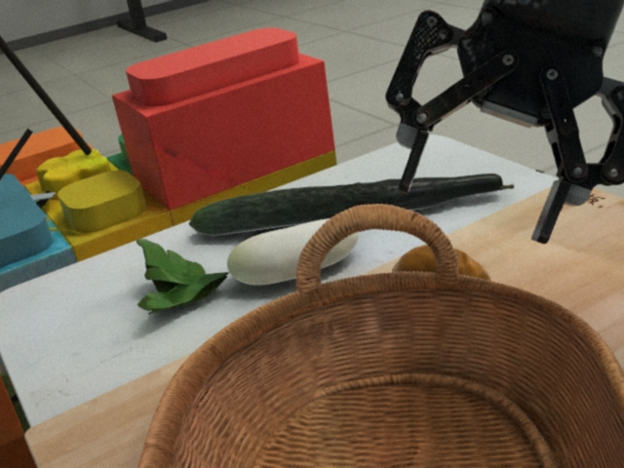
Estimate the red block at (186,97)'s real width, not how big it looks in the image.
Around 23.1 cm.
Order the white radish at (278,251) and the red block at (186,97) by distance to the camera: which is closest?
The white radish.
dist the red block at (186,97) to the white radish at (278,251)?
Around 49.8 cm.
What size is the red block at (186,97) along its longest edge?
Around 33.4 cm.
